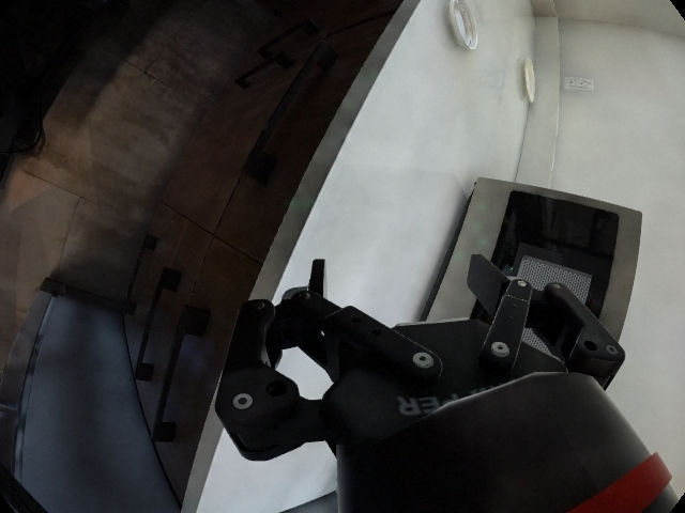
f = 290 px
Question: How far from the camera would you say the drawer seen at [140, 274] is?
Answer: The camera is 26.1 inches from the drawer seen at [140, 274].

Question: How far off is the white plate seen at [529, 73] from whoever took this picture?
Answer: Close to 26.2 inches.

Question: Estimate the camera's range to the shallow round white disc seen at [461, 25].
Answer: Estimated at 13.0 inches.

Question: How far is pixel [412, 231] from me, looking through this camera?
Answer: It's 14.2 inches away.

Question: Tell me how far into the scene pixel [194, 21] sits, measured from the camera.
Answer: Its depth is about 26.8 inches.

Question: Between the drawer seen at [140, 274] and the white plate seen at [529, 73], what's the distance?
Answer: My estimate is 53.0 inches.

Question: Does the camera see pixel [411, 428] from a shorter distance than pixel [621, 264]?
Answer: yes

